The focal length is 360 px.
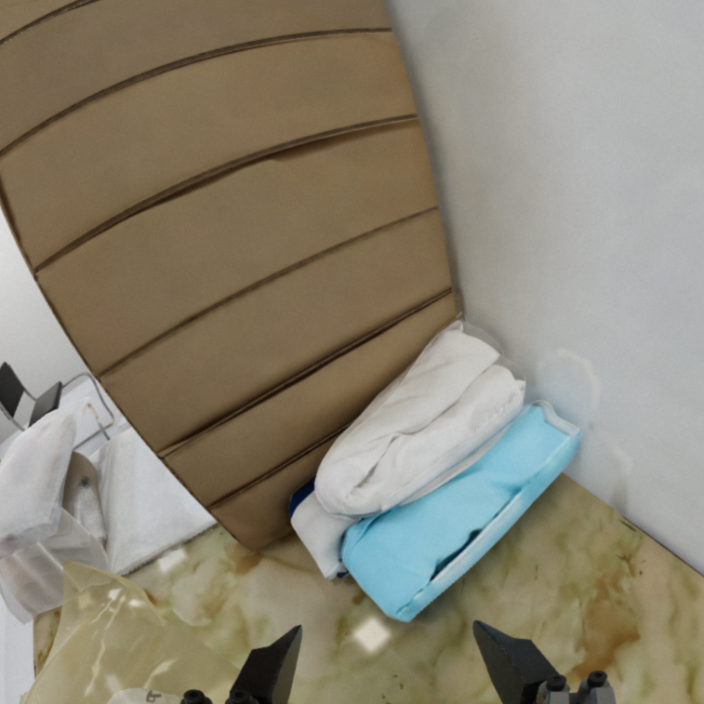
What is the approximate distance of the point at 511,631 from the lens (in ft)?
0.691

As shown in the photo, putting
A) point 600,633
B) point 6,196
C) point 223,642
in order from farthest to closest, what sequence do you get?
point 223,642 → point 600,633 → point 6,196

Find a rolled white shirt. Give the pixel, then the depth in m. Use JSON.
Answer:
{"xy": [409, 417], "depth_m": 0.307}

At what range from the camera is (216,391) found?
26.1 cm

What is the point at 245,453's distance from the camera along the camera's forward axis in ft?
0.964

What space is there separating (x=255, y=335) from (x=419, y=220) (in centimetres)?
16.9

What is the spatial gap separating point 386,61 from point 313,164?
0.113 metres

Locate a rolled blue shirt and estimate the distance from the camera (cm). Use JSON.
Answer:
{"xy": [378, 548], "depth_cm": 26.5}

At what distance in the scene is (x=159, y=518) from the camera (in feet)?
1.306

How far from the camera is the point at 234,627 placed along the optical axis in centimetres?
27.1

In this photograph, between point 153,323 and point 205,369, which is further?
point 205,369

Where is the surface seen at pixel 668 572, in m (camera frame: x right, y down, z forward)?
(0.284, 0.192, 0.188)

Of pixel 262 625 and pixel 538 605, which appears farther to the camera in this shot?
pixel 262 625

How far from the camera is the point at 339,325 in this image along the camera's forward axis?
29.6 centimetres

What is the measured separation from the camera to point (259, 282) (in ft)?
0.823

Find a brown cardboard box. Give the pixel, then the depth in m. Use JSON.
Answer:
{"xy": [240, 460], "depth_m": 0.294}

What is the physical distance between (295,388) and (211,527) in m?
0.241

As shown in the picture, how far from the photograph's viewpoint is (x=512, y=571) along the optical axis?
0.256 metres

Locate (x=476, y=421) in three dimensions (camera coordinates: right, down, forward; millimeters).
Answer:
(103, 57, 283)

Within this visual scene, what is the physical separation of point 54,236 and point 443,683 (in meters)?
0.421
